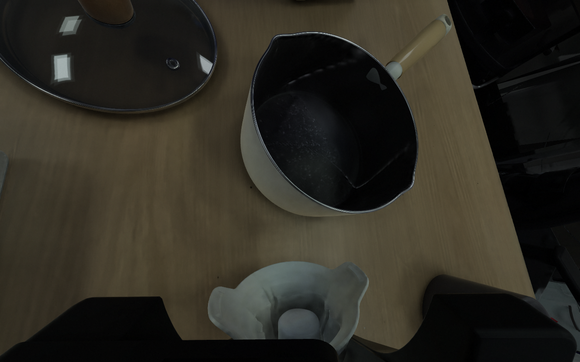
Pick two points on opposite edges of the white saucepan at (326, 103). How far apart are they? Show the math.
True span ≈ 16.5 cm
Edges: (250, 85), (415, 124)
Apparent span = √((415 - 250)² + (124 - 85)²) = 170 px
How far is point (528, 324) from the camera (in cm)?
3.8
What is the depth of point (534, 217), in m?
0.779
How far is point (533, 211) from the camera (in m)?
0.796
